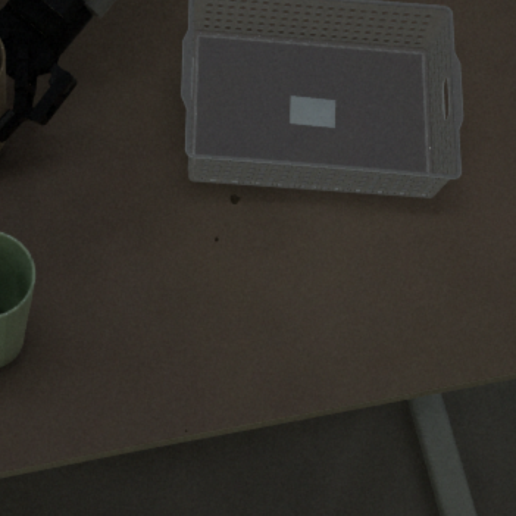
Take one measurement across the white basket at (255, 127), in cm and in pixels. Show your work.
Physical size ≈ 29.9 cm
Opposite edges: (181, 82), (462, 102)
Size in the image = √((462 - 181)² + (102 - 82)²) = 282 px
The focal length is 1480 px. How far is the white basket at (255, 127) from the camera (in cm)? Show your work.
Depth = focal length · physical size / size in the image = 1480 · 29.9 / 282 = 156.9 cm
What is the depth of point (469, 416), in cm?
249.4
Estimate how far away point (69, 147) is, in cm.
157.2
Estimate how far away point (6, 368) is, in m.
1.460
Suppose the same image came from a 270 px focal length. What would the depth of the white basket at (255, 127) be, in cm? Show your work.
Depth = focal length · physical size / size in the image = 270 · 29.9 / 282 = 28.6 cm
